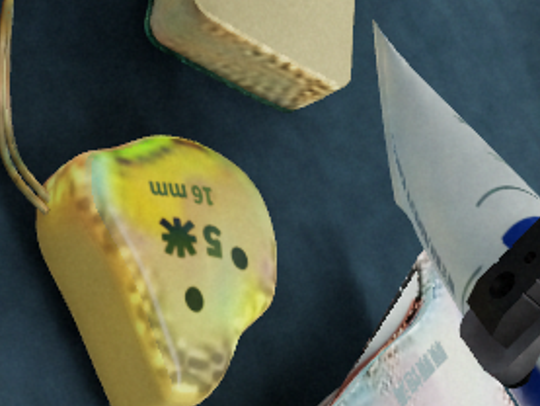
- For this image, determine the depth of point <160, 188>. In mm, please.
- That's 377 mm.
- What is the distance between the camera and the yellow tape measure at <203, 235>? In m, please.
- 0.380 m.
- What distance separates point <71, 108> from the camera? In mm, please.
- The camera is 414 mm from point <71, 108>.
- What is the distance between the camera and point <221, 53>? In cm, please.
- The depth is 44.4 cm.
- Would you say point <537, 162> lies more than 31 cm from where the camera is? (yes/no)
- yes
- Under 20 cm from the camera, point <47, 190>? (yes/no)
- no
